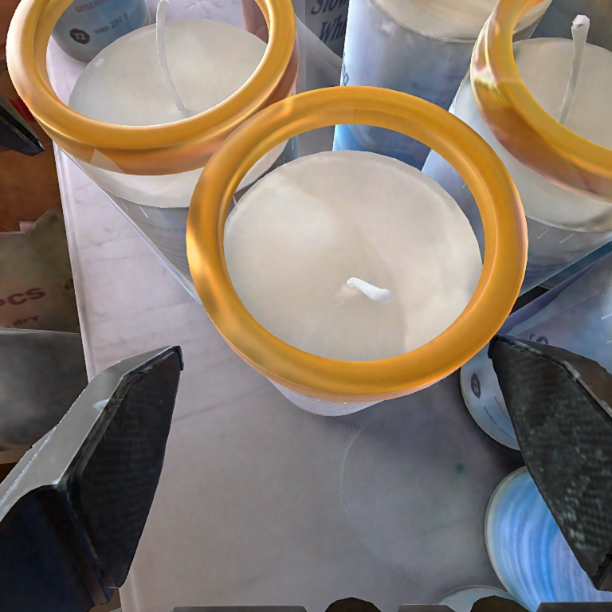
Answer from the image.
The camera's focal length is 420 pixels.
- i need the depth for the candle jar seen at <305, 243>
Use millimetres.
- 110 millimetres
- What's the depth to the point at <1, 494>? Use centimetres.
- 6.1 centimetres
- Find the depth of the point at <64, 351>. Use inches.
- 13.9 inches
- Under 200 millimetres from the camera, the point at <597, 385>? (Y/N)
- Y
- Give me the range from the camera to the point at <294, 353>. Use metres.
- 0.076 metres
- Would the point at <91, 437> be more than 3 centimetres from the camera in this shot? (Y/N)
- Y
